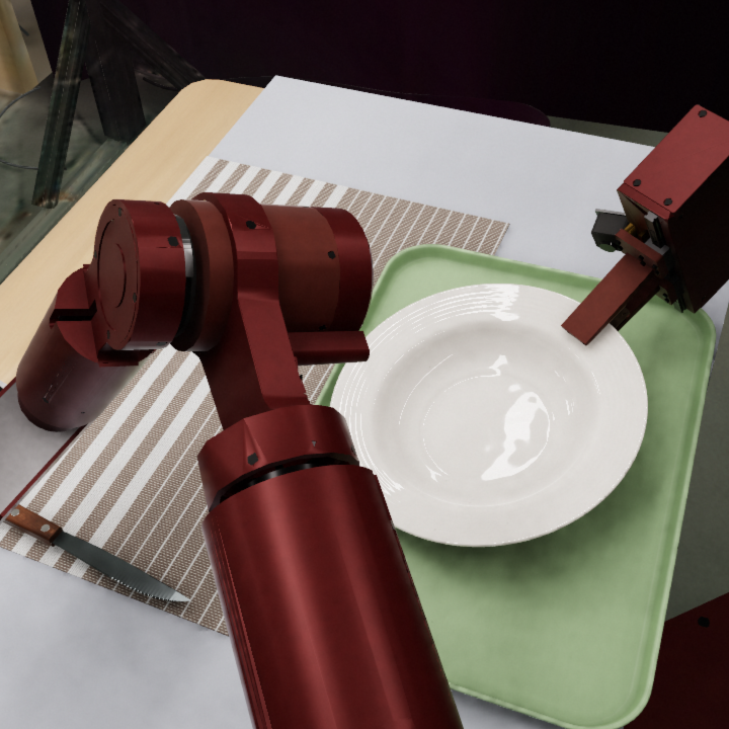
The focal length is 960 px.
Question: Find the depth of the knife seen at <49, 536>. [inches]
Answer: 25.0 inches

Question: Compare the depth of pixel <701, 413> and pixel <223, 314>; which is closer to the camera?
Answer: pixel <223, 314>

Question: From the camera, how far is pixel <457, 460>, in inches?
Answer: 26.4 inches

